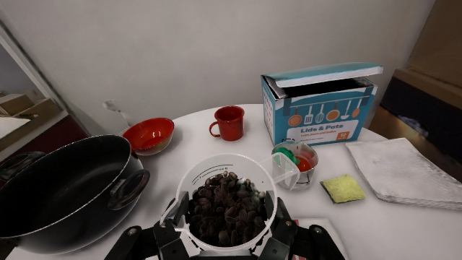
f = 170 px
On the wrist cam picture, the blue box at (338, 89) is away from where the fingers aim, vertically, by 10 centimetres up.
Measured at the fingertips, my distance to the small white folded cloth at (413, 176) is 42 centimetres.
Centering the tool tip on the blue box at (338, 89) calls for a sideways translation of 24 centimetres right.
